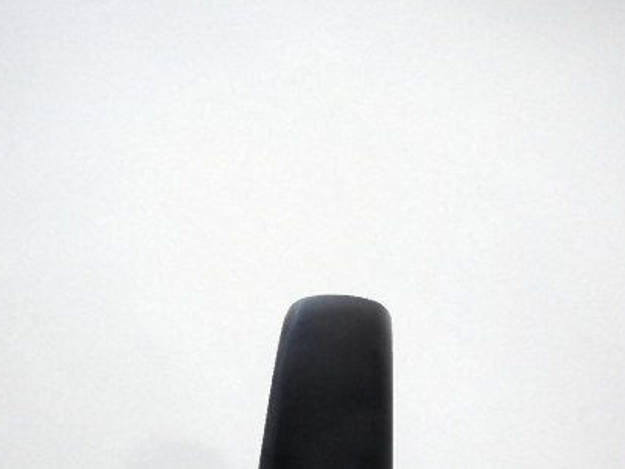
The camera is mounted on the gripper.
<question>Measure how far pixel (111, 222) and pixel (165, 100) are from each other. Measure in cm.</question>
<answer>~7.8 cm</answer>
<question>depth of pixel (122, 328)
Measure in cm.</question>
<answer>~25.4 cm</answer>
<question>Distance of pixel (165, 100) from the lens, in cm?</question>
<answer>~35.9 cm</answer>
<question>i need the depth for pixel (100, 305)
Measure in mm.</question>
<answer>~261 mm</answer>
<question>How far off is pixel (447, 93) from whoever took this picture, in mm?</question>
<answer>~367 mm</answer>
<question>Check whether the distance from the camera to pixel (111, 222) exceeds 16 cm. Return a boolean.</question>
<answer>true</answer>
